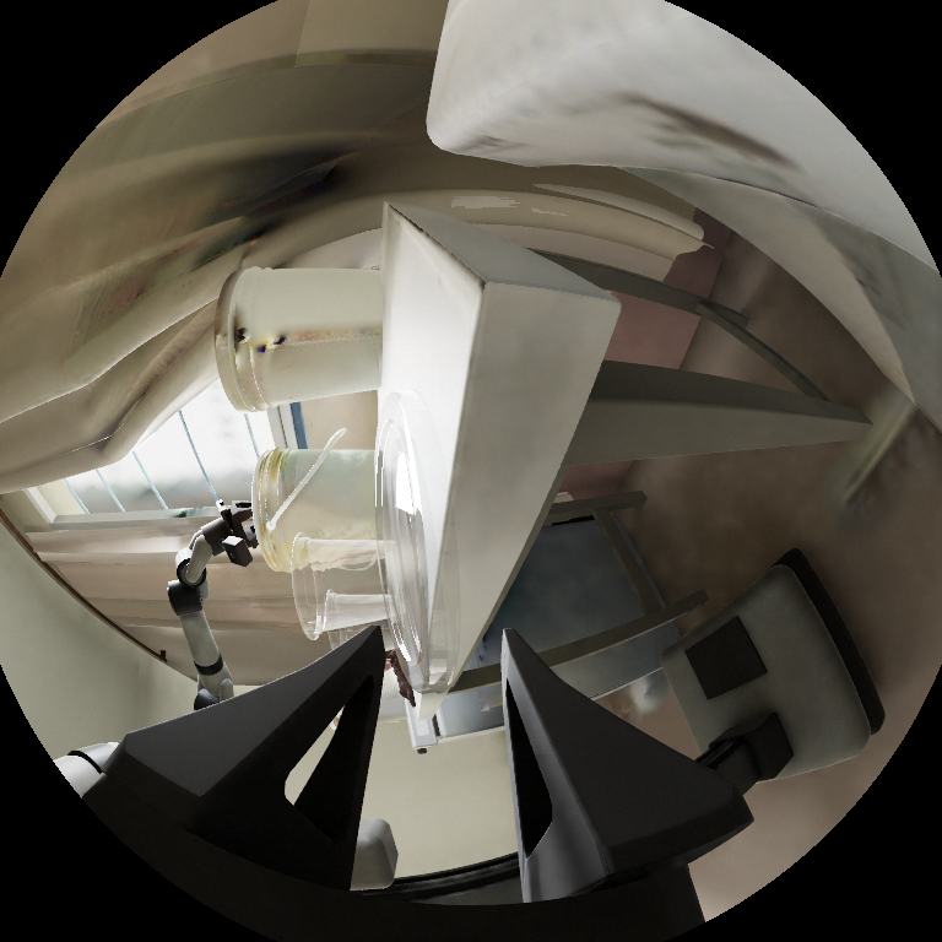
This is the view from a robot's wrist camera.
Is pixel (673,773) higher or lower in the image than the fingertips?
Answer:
Lower
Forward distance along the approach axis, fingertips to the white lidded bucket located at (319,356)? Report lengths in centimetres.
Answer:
30 cm
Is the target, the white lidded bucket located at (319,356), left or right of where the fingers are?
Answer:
Left
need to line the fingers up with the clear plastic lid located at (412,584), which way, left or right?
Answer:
Left
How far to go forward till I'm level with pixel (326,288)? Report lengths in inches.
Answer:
12 in
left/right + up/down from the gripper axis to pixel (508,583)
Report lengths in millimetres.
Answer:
Right: 38 mm, then down: 83 mm
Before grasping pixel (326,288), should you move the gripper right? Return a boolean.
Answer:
False
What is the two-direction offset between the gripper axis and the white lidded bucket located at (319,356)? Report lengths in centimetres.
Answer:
Left: 16 cm, then up: 10 cm
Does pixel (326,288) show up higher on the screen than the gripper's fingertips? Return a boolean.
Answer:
True
